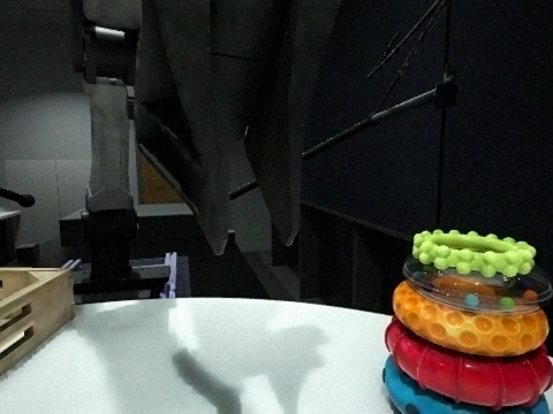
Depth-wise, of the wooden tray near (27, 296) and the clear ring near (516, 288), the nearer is the clear ring.
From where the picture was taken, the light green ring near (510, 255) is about 19 centimeters away.
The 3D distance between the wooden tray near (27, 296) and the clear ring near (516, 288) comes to 35 centimeters.
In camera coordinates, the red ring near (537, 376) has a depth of 19 centimeters.
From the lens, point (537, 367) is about 19 centimeters away.
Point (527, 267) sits 19 centimeters from the camera.
